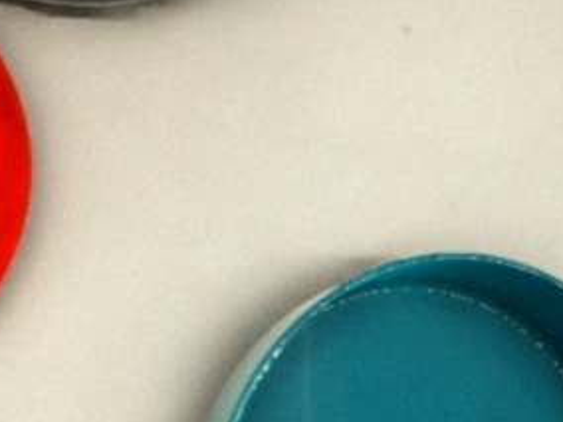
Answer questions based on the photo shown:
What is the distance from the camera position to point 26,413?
0.18 meters

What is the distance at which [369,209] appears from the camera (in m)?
0.22

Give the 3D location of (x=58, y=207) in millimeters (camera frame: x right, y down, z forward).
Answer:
(-49, -1, 194)

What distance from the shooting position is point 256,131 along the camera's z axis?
0.21 meters

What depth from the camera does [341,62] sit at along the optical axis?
223 mm

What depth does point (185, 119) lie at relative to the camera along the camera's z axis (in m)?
0.21

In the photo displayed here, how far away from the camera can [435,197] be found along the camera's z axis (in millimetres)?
223

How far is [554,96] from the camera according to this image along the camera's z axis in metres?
0.24

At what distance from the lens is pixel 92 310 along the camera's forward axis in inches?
7.51

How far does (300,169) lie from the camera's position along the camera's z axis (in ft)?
0.70
